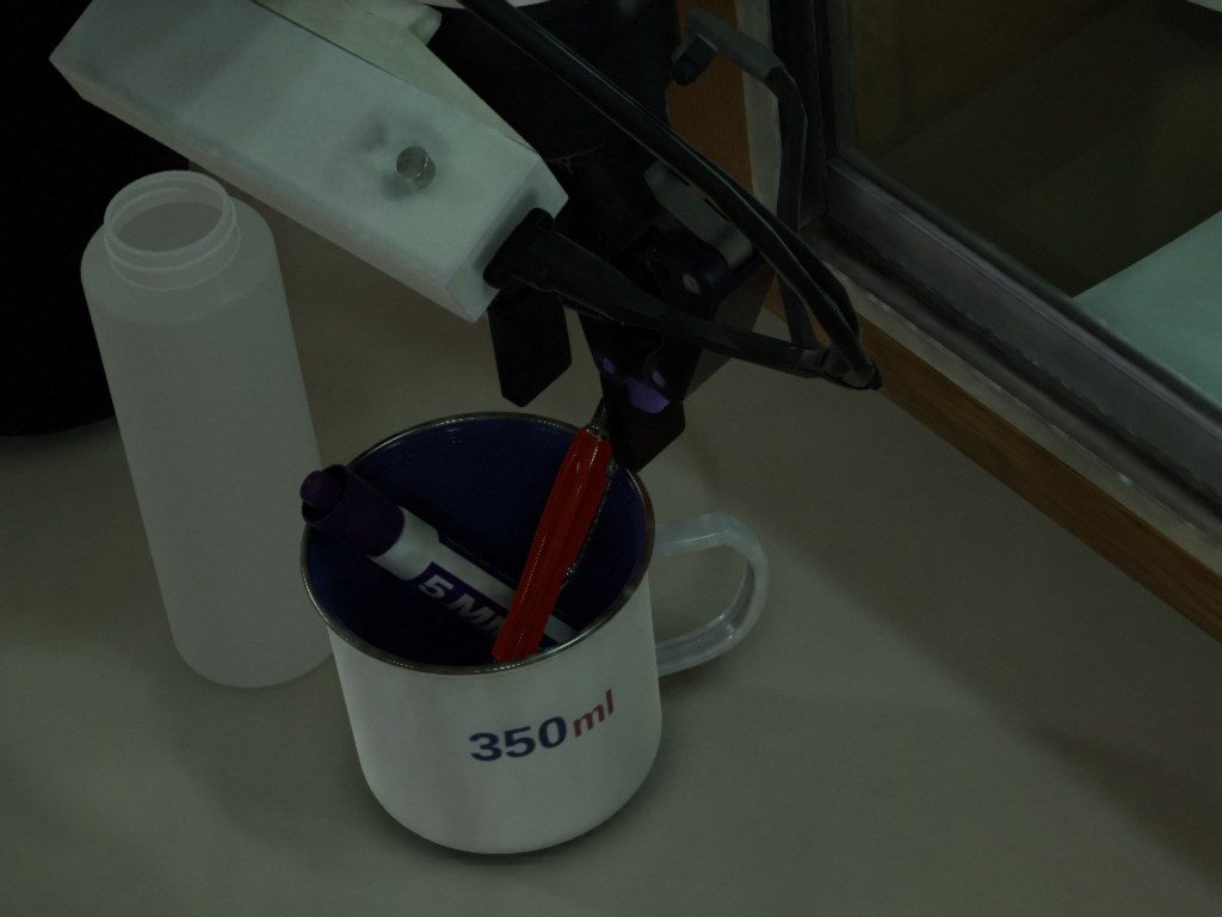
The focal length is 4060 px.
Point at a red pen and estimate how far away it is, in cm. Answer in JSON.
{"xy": [573, 512], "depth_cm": 111.4}
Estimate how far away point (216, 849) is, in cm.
115.2
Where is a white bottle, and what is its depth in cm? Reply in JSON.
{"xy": [238, 459], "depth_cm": 112.3}
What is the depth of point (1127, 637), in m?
1.176
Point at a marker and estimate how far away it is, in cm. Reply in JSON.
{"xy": [460, 572], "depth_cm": 112.5}
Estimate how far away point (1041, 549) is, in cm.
120.3
